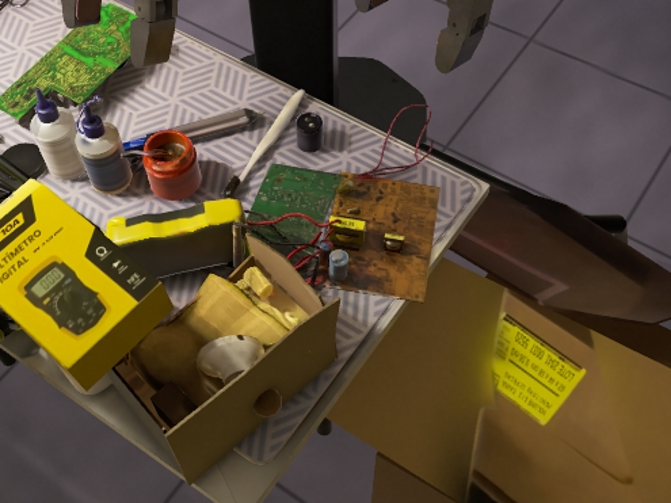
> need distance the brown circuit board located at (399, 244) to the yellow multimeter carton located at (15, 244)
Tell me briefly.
16.5 in
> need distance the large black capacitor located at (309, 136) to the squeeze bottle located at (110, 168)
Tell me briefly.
9.6 in
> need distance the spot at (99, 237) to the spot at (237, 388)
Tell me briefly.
7.4 in
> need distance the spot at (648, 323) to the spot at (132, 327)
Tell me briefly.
25.5 in
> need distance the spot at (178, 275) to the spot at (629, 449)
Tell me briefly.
21.7 in
